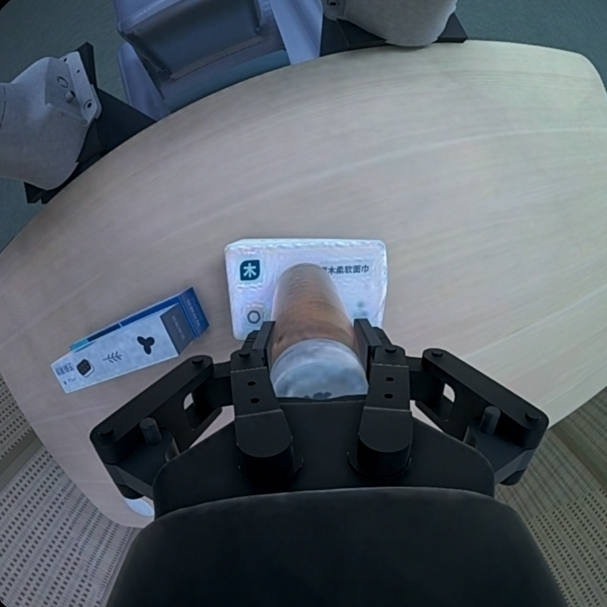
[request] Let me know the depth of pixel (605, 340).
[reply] 36.2 cm
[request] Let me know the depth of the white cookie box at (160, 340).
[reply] 26.6 cm
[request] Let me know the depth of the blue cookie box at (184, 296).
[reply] 31.5 cm
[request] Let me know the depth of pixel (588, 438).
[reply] 60.7 cm
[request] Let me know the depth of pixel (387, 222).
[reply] 32.0 cm
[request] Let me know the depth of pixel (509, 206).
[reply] 30.8 cm
